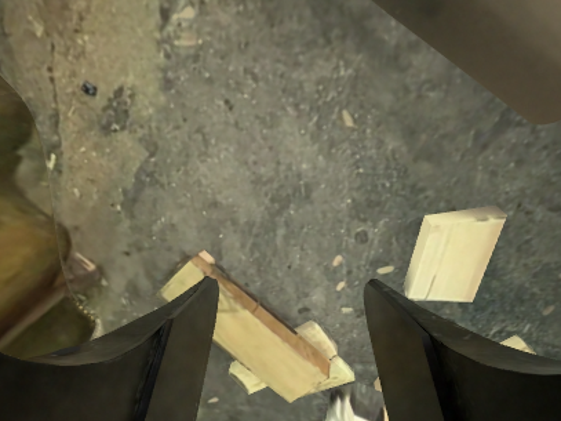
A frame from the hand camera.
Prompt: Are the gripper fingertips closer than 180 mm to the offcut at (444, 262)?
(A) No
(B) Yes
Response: B

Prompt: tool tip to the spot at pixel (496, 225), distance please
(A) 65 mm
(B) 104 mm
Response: B

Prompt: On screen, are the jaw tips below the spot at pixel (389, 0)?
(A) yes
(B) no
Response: A

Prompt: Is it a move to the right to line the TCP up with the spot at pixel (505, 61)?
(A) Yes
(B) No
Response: A

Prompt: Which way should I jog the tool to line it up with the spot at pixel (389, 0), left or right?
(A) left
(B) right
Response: B

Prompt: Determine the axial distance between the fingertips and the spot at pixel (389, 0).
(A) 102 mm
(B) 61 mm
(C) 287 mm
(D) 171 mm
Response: B

